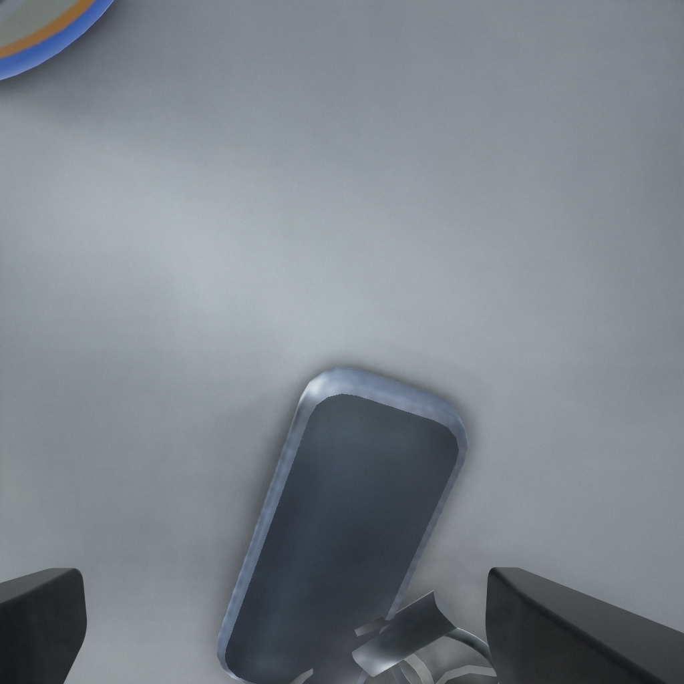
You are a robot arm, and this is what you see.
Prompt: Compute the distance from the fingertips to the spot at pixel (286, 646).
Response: Roughly 3.7cm.

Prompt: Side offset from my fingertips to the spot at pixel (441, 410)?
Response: 2.4cm to the right.

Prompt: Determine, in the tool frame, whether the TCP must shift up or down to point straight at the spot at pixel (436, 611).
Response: Down.

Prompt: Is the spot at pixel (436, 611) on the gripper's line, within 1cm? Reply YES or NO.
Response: NO.

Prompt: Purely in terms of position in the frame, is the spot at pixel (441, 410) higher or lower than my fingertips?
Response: Higher.

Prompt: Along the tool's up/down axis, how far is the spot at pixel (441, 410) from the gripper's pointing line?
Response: 2.0cm up.

